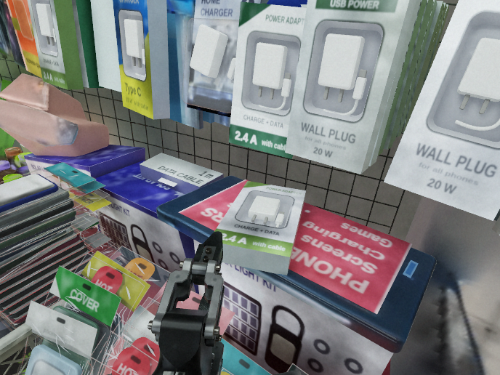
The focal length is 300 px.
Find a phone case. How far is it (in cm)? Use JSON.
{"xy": [6, 190], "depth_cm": 47.3}
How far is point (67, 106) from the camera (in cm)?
65.9
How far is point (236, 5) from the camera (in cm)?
38.5
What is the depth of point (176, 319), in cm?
18.0
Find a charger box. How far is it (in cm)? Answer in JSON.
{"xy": [259, 237], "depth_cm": 34.6}
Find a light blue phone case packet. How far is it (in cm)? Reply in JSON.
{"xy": [57, 365], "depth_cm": 35.2}
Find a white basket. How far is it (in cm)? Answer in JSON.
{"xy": [13, 346], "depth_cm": 36.3}
